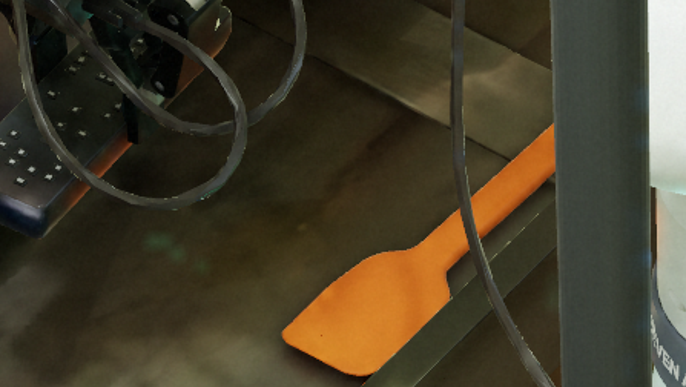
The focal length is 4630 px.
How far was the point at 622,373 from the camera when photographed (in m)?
1.511

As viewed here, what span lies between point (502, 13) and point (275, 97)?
552 millimetres

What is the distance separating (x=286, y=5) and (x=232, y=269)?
19.7 cm

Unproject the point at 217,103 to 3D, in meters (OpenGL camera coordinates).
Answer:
(-0.067, 0.048, -2.479)

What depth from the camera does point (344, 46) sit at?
2503 millimetres

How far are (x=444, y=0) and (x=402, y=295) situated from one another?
230 mm

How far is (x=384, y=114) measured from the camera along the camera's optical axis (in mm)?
2469

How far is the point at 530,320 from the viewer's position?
2.295 m

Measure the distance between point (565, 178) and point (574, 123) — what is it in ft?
0.089

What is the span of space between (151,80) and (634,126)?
2.312ft

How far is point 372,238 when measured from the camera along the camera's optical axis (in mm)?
2406

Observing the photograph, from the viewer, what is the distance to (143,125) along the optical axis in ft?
7.082

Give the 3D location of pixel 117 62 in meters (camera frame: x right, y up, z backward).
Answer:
(-0.104, 0.060, -2.126)

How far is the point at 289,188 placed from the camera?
243.3cm

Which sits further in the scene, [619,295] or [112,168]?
[112,168]

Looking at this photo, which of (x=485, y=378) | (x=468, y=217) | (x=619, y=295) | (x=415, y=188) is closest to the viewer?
(x=619, y=295)

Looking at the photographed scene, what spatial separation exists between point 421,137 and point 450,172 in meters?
0.031

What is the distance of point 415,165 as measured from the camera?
8.013 ft

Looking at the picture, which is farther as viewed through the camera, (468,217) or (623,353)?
(468,217)

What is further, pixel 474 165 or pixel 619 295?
pixel 474 165

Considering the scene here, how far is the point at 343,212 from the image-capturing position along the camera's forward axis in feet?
7.938

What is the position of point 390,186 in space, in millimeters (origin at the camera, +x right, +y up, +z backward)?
(25, 4, -2432)

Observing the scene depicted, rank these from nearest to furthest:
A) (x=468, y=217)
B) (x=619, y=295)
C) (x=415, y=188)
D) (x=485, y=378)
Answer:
(x=619, y=295), (x=468, y=217), (x=485, y=378), (x=415, y=188)
